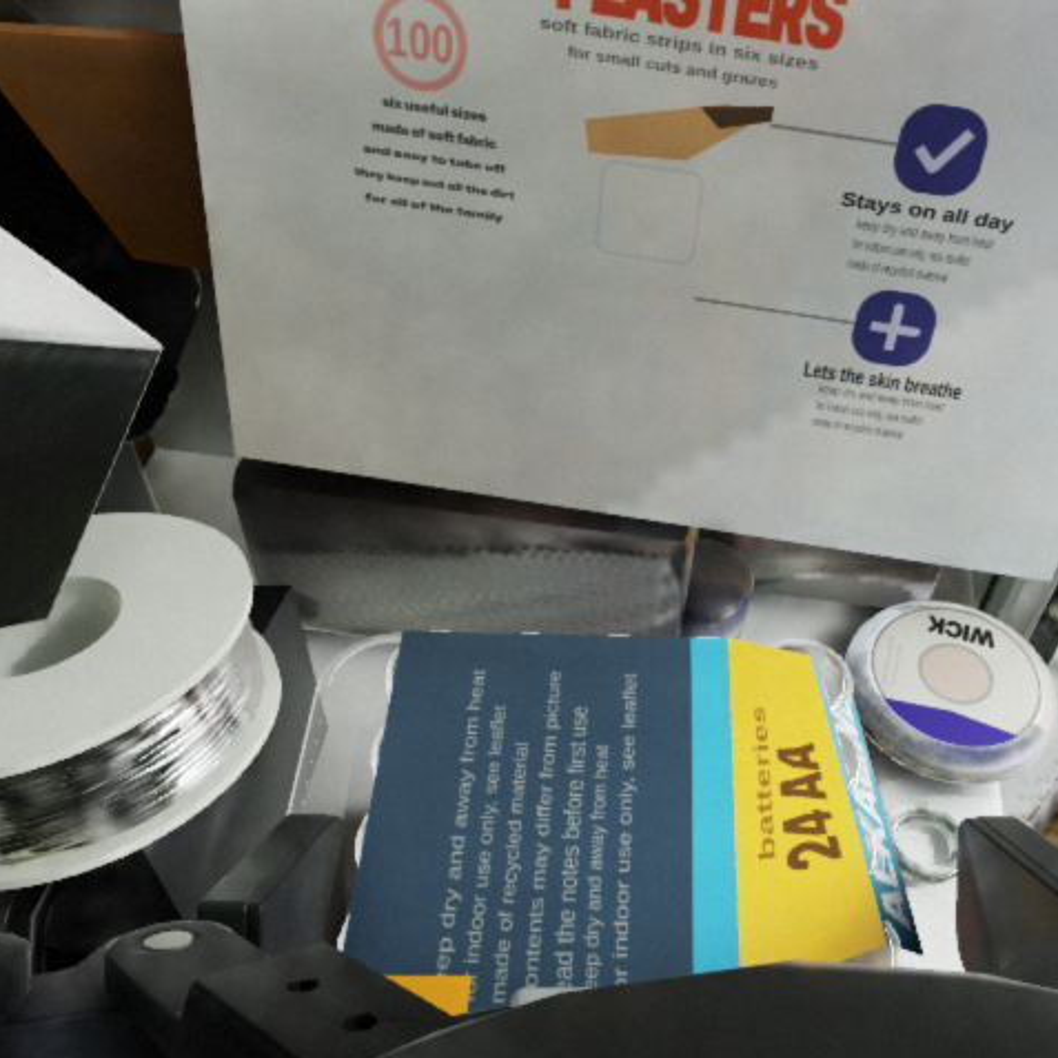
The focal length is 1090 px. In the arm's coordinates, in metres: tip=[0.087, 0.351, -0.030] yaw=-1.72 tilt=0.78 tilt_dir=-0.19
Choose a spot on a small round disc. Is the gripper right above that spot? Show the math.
Small round disc: at (968, 708)
Going straight down, the gripper lands at: (634, 937)
Offset right in the image ≈ 0.066 m
Offset up in the image ≈ 0.042 m
Image right, in the arm's axes = (cos(yaw), sin(yaw)) = (cos(-1.72), sin(-1.72)) = (-0.149, -0.989)
Image up, in the arm's axes = (-sin(yaw), cos(yaw)) = (0.989, -0.149)
Move = offset right × image right + offset up × image up = 0.066 × (-0.149, -0.989) + 0.042 × (0.989, -0.149) = (0.032, -0.072) m
New position = tip + move = (0.087, 0.351) + (0.032, -0.072) = (0.119, 0.279) m
Length of the move = √(0.032² + (-0.072)²) = 0.079 m
Lined up (within 0.02 m)? 0.079 ≥ 0.02, so no
